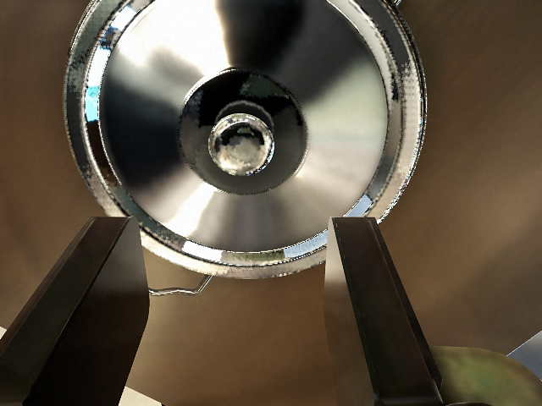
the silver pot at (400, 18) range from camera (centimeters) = 11
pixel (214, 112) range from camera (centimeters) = 12
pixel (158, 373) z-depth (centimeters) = 21
